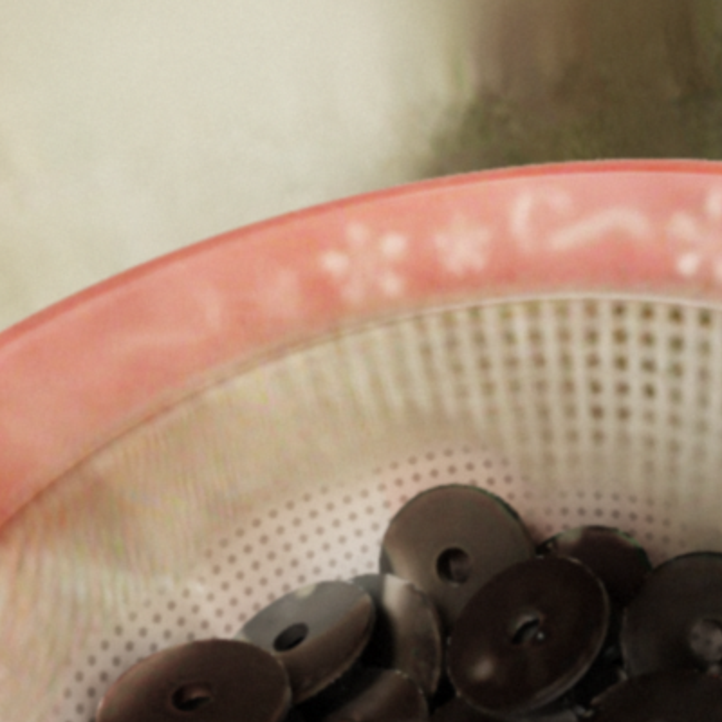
Question: does the dark round disc @ (x=186, y=686) sit further than 96 millimetres away from the lens
Reply YES or NO.
Answer: YES.

Question: Could you work out the distance between pixel (x=11, y=609) and the dark round disc @ (x=186, y=686) in millimetres?
Answer: 30

Question: what is distance between pixel (x=165, y=98) and pixel (x=129, y=139)
(in millimetres)
Answer: 18

Question: Estimate the camera's range to pixel (x=11, y=609). (in millimetres)
Answer: 182

Question: For this image, determine the depth of pixel (x=120, y=679). (in millimetres)
Answer: 193

Question: What's the z-distance of pixel (x=165, y=98) from the camera in millimetres?
Answer: 372

